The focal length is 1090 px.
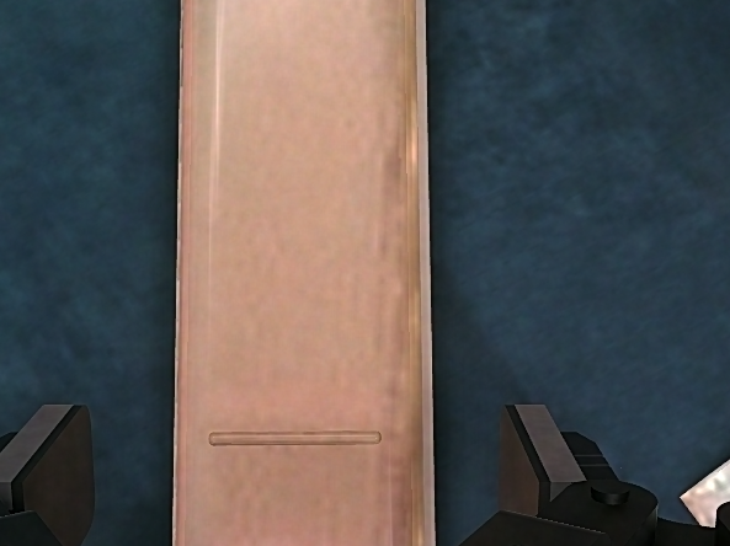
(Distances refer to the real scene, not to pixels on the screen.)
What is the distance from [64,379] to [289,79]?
0.242 ft

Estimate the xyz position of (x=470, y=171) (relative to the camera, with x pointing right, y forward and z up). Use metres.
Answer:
(0.021, 0.222, 0.020)

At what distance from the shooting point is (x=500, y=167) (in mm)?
222

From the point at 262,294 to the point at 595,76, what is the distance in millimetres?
85

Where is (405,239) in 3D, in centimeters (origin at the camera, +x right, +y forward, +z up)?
(0.7, 19.7, 0.6)

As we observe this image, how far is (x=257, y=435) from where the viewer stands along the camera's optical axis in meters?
0.188

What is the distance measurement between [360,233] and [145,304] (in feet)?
0.164

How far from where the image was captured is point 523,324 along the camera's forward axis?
0.216 m

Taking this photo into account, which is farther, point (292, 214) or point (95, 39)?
point (95, 39)

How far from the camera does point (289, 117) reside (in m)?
0.198

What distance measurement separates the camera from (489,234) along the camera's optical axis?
22.0cm

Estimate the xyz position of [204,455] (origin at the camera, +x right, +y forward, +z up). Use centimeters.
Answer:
(-2.8, 18.8, -3.2)

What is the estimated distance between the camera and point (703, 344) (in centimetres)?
21.6

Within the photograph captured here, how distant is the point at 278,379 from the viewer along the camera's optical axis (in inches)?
7.48

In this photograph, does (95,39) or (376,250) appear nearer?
(376,250)

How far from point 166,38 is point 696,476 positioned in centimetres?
13.8

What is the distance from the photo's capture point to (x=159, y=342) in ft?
0.708

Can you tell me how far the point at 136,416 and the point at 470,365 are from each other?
0.218ft

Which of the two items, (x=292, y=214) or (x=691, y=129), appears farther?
(x=691, y=129)

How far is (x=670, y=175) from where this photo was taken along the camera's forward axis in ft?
0.727
